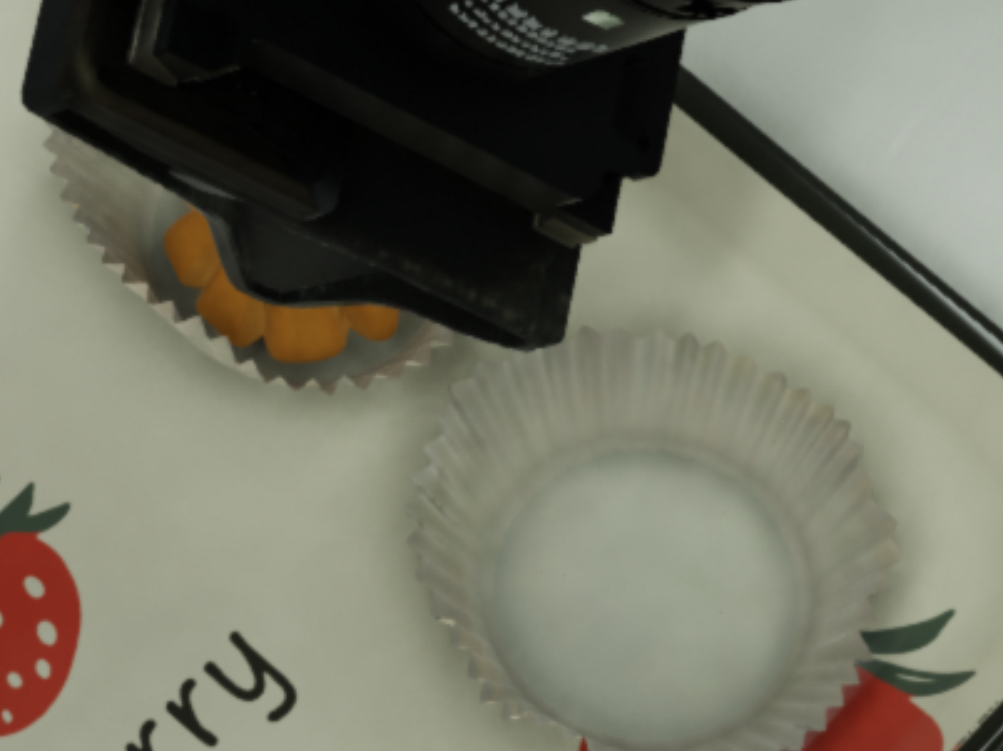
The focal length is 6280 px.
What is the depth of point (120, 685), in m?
1.061
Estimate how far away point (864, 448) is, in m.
1.078
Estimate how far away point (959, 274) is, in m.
1.096
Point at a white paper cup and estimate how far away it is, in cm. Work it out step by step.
Pixel: (494, 483)
Edge pixels: (436, 439), (863, 661)
Apparent size = √((863 - 436)² + (661 - 439)²) = 481 px
Physical size ≈ 8.0 cm
Depth = focal length · physical size / apparent size = 6280 · 8.0 / 481 = 104.4 cm
